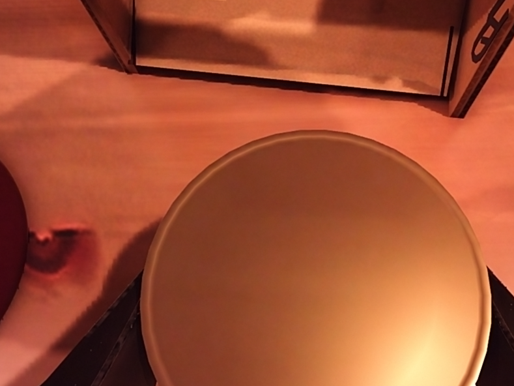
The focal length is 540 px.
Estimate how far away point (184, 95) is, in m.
0.23
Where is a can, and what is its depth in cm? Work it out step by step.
Location: (377, 289)
Edges: (140, 307), (491, 307)
Apparent span = 491 − 140 = 351 px
True span ≈ 6.7 cm
Depth = focal length × true span / apparent span = 540 × 6.7 / 351 = 10.3 cm
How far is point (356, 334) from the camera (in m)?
0.10
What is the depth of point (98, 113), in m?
0.23
